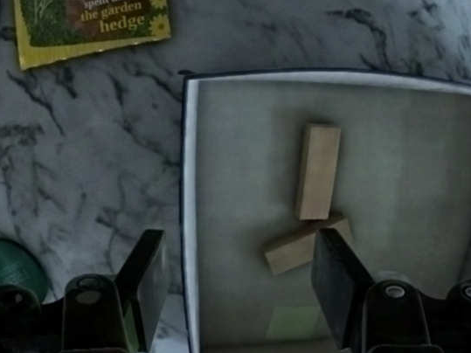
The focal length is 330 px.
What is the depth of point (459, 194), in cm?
28.6
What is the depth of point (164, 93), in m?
0.252
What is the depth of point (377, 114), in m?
0.263
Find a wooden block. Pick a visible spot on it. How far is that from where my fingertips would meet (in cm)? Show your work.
Where the fingertips would meet: at (239, 253), depth ≈ 11.0 cm
Wooden block: at (314, 163), depth ≈ 25.1 cm
Forward = object depth - fingertip depth = 25.1 - 11.0 = 14.1 cm
Right of the fingertips ≈ 6.2 cm
Down from the fingertips ≈ -2.3 cm
Total distance = √(forward² + right² + down²) = √(14.1² + 6.2² + (-2.3)²) = 15.6 cm
